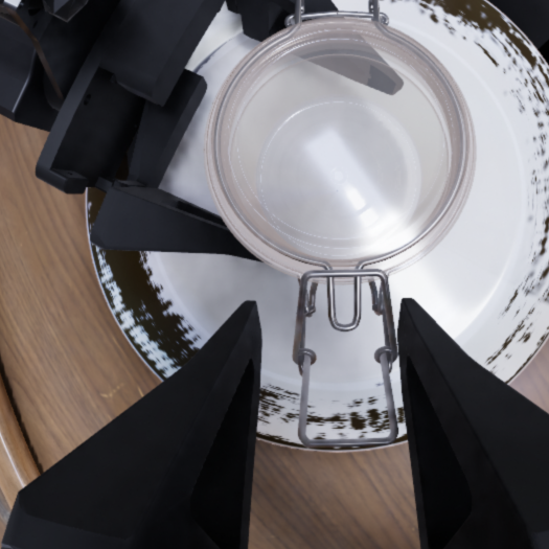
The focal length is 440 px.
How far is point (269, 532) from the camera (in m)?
0.222
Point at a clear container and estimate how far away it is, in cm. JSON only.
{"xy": [375, 174], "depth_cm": 11.0}
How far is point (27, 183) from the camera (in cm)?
21.8
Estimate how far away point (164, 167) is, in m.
0.182
